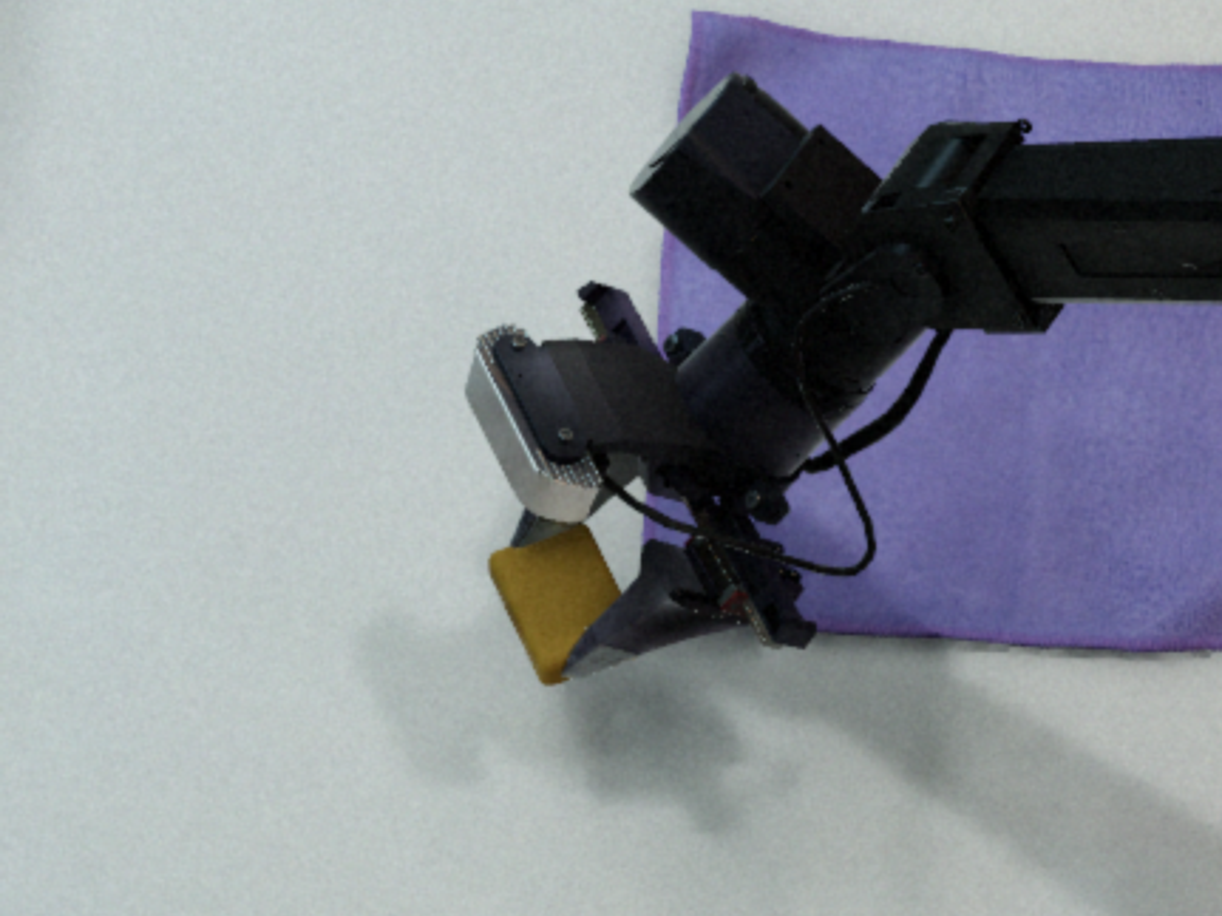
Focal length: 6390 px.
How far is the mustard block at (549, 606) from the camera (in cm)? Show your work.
Real size ≈ 4.1 cm
Edges: (513, 624), (612, 577)
Size in pixels = √((612 − 513)² + (624 − 577)²) = 110 px
Depth = focal length × real size ÷ size in pixels = 6390 × 4.1 ÷ 110 = 238.2 cm
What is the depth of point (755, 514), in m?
2.329
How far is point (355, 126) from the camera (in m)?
2.604
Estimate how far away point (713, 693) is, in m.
2.435
